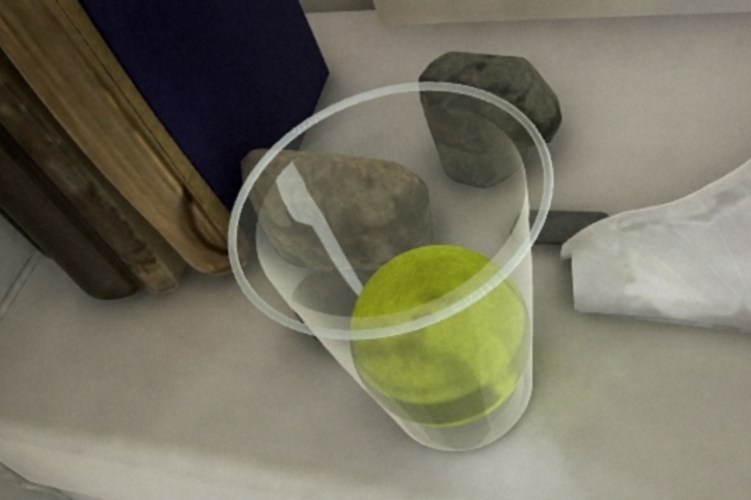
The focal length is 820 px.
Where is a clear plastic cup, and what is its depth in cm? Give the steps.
Pixel: (362, 214)
Edges: (371, 396), (403, 84)
Size in the image = √((403 − 371)² + (396 − 84)²) = 314 px
Real size ≈ 10.0 cm
Distance from the camera = focal length × real size / size in the image = 820 × 10.0 / 314 = 26.1 cm
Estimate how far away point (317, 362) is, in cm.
35.0
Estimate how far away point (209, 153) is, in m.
0.35
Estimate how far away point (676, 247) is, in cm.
29.7
